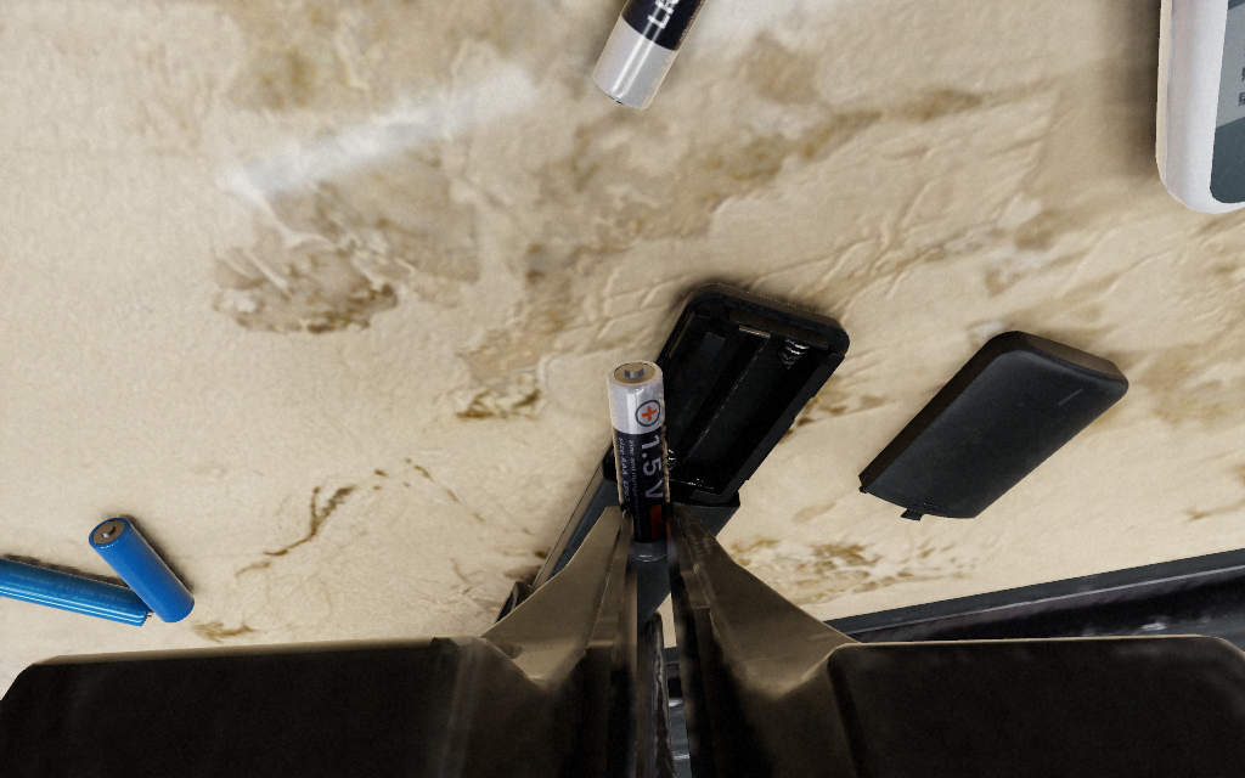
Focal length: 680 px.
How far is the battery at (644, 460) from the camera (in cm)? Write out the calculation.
Physical span ≈ 1.0 cm
Edge pixels: (615, 463), (667, 458)
Span in the image = √((667 − 615)² + (463 − 458)²) = 52 px
Depth = focal length × physical span ÷ span in the image = 680 × 1.0 ÷ 52 = 13.1 cm
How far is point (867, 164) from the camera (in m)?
0.13
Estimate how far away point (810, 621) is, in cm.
8.2
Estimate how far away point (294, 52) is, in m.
0.11
